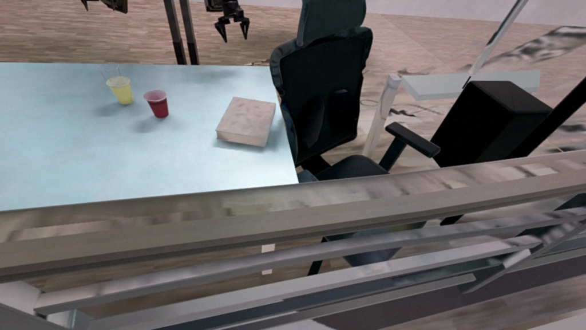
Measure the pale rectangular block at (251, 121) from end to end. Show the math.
Actual size ~ 17.4 cm
Edges: (222, 117), (271, 125)
Size in the image = sqrt((271 - 222)**2 + (125 - 117)**2) = 50 px
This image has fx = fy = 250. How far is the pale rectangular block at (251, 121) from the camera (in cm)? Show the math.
Distance = focal length * actual size / size in the image = 250 * 17.4 / 50 = 87.0 cm
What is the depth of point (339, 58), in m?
1.04
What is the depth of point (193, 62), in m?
1.85
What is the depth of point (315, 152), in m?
1.20
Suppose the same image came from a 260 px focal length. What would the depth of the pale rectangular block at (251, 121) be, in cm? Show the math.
Distance = focal length * actual size / size in the image = 260 * 17.4 / 50 = 90.5 cm
